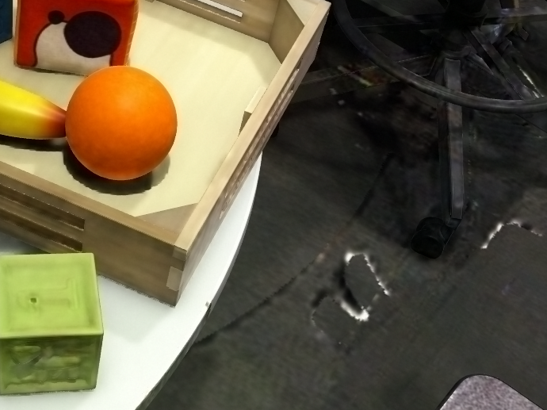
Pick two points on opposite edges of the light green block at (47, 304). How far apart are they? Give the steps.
Physical size: about 7.4 cm
Edge pixels: (45, 253), (51, 391)
Size in pixels = sqrt((51 - 45)^2 + (391 - 253)^2) = 138 px
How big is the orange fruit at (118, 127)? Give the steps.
Physical size: about 7.1 cm
Edge pixels: (95, 173), (146, 72)
Size in pixels = sqrt((146 - 95)^2 + (173 - 72)^2) = 113 px
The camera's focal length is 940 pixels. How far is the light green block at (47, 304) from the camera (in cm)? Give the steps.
Distance from the camera = focal length * physical size / size in pixels = 940 * 7.4 / 138 = 50.4 cm
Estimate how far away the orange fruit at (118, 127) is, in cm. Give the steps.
Distance from the camera = focal length * physical size / size in pixels = 940 * 7.1 / 113 = 59.1 cm
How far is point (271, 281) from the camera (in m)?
1.544
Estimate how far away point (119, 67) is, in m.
0.582
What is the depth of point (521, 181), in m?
1.819
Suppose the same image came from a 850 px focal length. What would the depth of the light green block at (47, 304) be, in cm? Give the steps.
Distance from the camera = focal length * physical size / size in pixels = 850 * 7.4 / 138 = 45.6 cm
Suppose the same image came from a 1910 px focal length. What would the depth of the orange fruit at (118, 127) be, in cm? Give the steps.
Distance from the camera = focal length * physical size / size in pixels = 1910 * 7.1 / 113 = 120.0 cm
